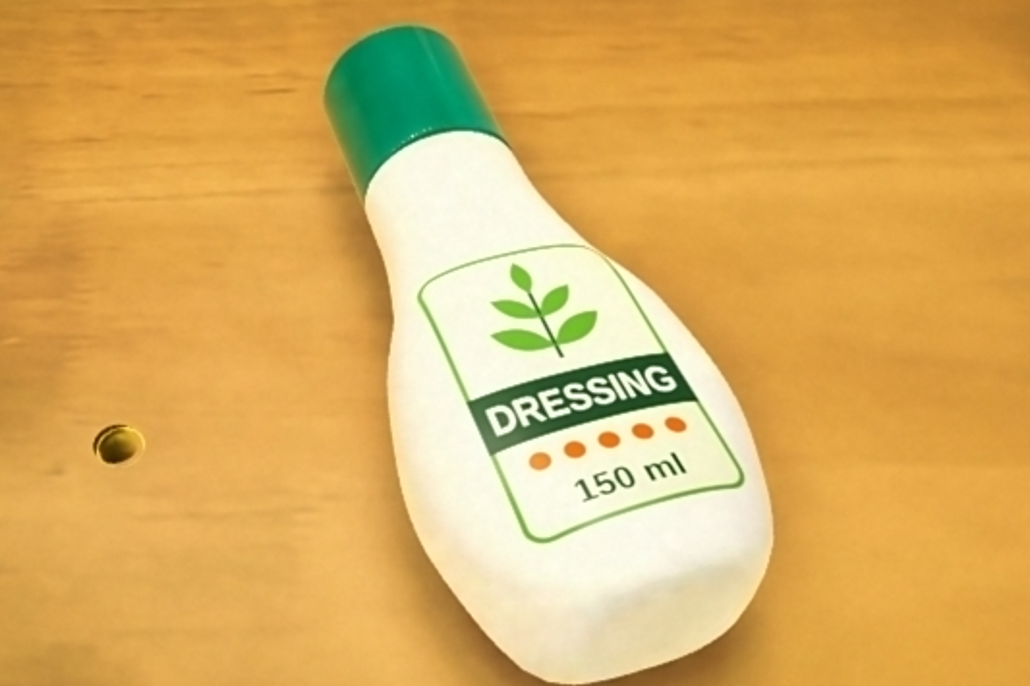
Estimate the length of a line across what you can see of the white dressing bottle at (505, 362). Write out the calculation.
Physical span ≈ 5.6 cm
Opposite edges: (394, 446), (627, 271)
Span in the image = √((627 - 394)² + (446 - 271)²) = 291 px
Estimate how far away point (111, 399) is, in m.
0.253
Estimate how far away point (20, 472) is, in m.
0.243
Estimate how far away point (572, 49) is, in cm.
31.3
